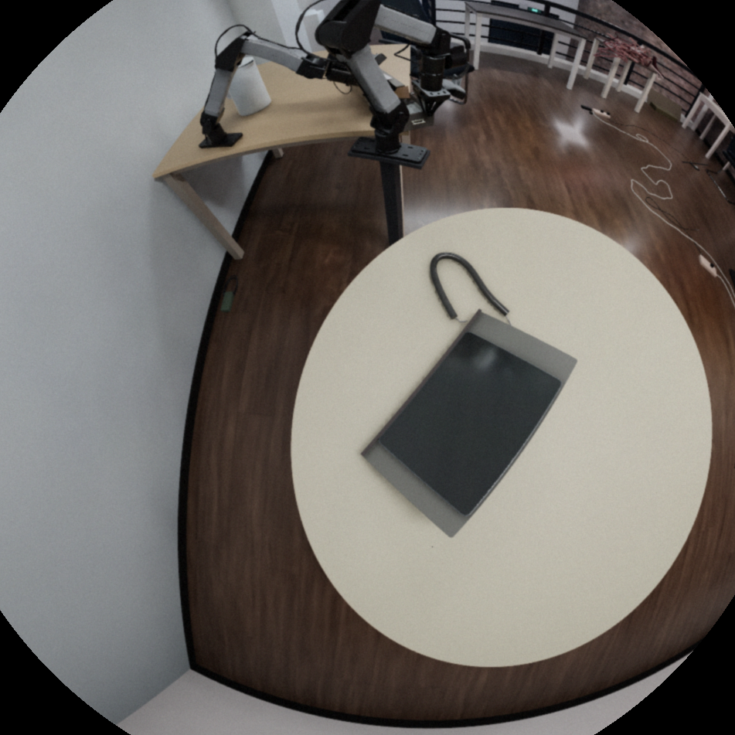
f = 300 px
(1) Out of the tablet stand at (390, 464) and the black bent tube at (437, 256), which is closer in? Answer in JSON.
Solution: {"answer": "tablet stand"}
(2) Camera-to-point at (495, 503) range? Use cm. Answer in JSON.
Solution: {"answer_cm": 45.5}
(3) Depth reading at the point at (297, 233)? Use cm. Answer in JSON.
Solution: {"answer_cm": 154.6}
(4) How far does the point at (556, 437) lie from the point of view of this shot? Use cm. Answer in JSON.
Solution: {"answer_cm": 46.6}
(5) Depth estimate for the point at (193, 224), please. Use cm. Answer in JSON.
Solution: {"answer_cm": 119.5}
